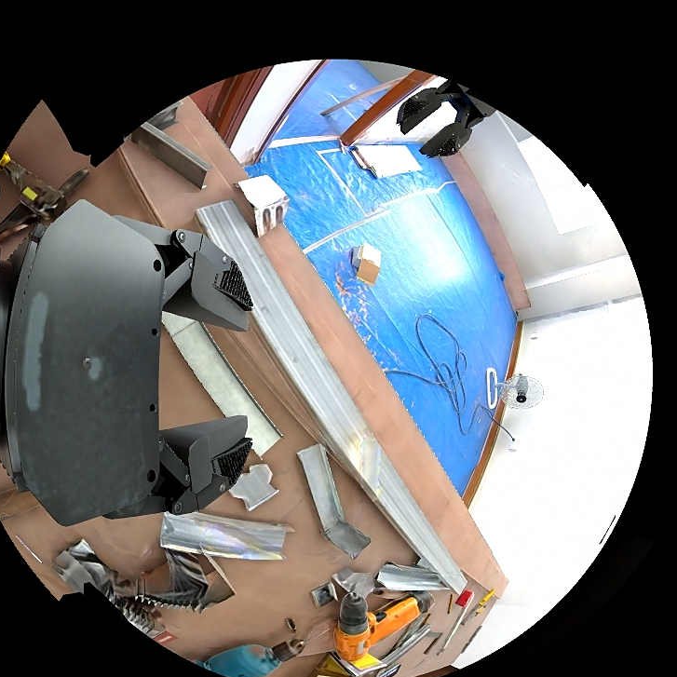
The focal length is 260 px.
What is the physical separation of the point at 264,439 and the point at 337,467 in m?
0.11

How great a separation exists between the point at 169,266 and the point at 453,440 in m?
2.04

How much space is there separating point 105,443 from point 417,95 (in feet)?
1.48

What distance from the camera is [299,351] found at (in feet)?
0.89

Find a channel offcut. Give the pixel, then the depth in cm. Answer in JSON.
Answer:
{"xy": [181, 529], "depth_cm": 18.8}

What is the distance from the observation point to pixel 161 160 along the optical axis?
212mm

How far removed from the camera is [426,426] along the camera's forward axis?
5.022ft

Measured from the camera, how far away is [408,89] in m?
1.05

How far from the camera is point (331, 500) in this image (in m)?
0.30

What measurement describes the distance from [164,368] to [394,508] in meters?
0.35

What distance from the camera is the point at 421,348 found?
1.61m

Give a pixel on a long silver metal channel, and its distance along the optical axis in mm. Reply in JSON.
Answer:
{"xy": [223, 230], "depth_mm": 238}

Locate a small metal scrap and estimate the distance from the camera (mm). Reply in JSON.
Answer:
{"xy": [247, 487], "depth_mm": 239}

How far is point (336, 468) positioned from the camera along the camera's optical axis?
317mm

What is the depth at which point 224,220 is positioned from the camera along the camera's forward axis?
24.1 centimetres

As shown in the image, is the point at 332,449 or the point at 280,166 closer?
the point at 332,449

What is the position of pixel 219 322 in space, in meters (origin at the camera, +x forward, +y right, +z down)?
(0.153, -0.075, -0.010)

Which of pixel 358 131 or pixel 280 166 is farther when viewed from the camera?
pixel 358 131

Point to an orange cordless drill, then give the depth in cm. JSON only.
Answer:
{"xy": [405, 608], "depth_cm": 28.6}

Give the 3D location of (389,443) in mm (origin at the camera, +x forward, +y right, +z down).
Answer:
(355, 75, 153)
